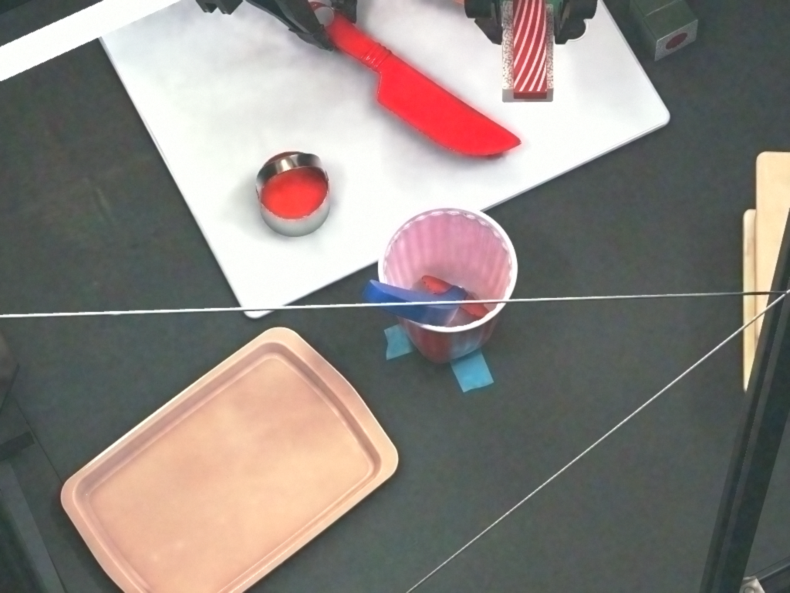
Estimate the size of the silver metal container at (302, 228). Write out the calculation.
Real size ≈ 6.4 cm
Edges: (293, 151), (293, 237)
Apparent size = 237 - 151 = 86 px
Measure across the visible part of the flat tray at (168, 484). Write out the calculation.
Real size ≈ 22.7 cm
Edges: (105, 573), (352, 386)
Apparent size = sqrt((352 - 105)^2 + (573 - 386)^2) = 310 px
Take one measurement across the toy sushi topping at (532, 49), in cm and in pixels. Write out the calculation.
Real size ≈ 2.3 cm
Edges: (513, 49), (546, 49)
Apparent size = 546 - 513 = 33 px
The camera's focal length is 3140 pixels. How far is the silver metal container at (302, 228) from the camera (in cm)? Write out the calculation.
Depth = focal length * real size / apparent size = 3140 * 6.4 / 86 = 233.7 cm
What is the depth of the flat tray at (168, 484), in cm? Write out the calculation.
Depth = focal length * real size / apparent size = 3140 * 22.7 / 310 = 229.9 cm
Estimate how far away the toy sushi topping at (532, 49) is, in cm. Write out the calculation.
Depth = focal length * real size / apparent size = 3140 * 2.3 / 33 = 218.8 cm
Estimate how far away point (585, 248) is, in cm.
236.5
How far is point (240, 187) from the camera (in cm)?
238.4
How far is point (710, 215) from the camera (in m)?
2.37
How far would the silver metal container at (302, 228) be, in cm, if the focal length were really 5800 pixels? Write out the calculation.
Depth = focal length * real size / apparent size = 5800 * 6.4 / 86 = 431.6 cm
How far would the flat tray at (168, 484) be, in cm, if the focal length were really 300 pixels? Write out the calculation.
Depth = focal length * real size / apparent size = 300 * 22.7 / 310 = 22.0 cm
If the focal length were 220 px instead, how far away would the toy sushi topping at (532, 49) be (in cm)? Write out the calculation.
Depth = focal length * real size / apparent size = 220 * 2.3 / 33 = 15.3 cm
